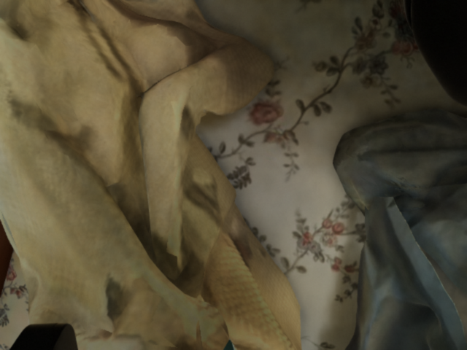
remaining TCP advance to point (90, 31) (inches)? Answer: 5 inches
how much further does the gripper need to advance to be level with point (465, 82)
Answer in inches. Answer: 5 inches
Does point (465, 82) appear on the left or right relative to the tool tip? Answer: right
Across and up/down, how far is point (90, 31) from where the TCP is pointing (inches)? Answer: left: 3 inches; up: 2 inches
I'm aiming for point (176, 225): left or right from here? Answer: left
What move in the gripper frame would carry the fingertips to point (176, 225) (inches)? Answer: left: 1 inch; down: 1 inch; forward: 4 inches
